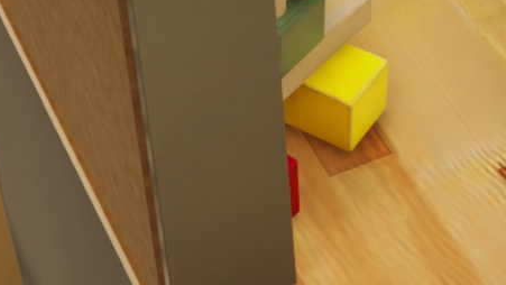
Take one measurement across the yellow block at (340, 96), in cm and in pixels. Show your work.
Actual size: about 4.1 cm
Edge pixels: (310, 134), (374, 55)
Apparent size = sqrt((374 - 310)^2 + (134 - 55)^2) = 102 px
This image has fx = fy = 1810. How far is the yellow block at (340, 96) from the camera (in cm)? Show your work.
Depth = focal length * actual size / apparent size = 1810 * 4.1 / 102 = 72.8 cm
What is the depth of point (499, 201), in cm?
69.4
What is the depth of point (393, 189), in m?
0.70
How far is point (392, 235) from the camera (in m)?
0.69
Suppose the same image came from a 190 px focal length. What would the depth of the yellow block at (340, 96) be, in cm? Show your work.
Depth = focal length * actual size / apparent size = 190 * 4.1 / 102 = 7.6 cm
